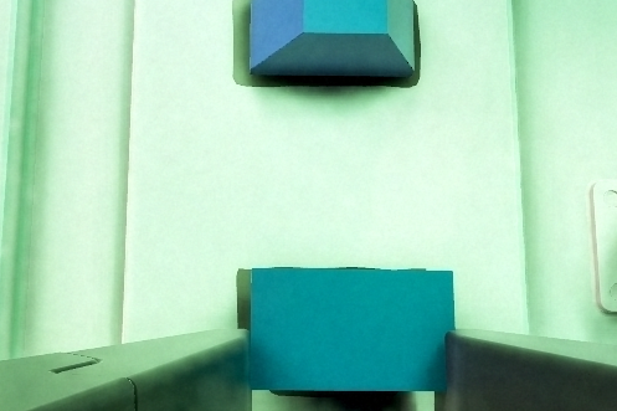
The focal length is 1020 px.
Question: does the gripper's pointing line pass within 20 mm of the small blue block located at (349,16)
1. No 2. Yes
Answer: 1. No

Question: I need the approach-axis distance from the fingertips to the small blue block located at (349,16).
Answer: 14 mm

